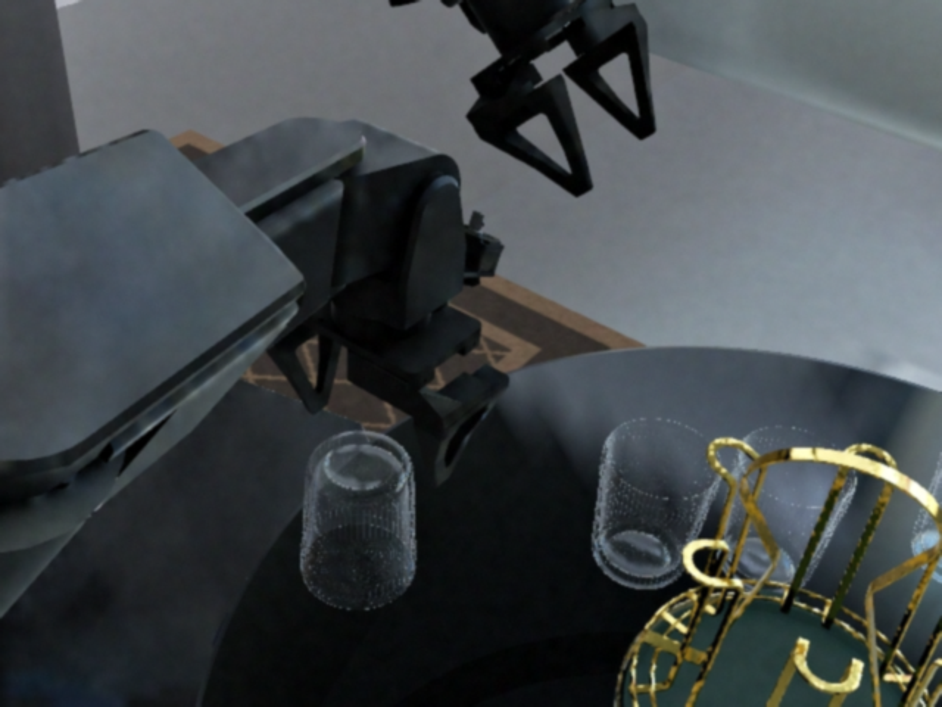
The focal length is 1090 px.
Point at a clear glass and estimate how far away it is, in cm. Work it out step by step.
Pixel: (643, 517)
Opposite edges: (640, 589), (669, 420)
Size in pixels = √((669 - 640)² + (589 - 420)²) = 171 px
Actual size ≈ 11.7 cm
Distance from the camera = focal length × actual size / size in pixels = 1090 × 11.7 / 171 = 74.6 cm
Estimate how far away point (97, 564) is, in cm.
97.6
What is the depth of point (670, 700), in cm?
68.1
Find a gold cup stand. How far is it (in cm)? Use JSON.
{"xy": [766, 653], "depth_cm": 71.5}
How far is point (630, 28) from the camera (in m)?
0.74
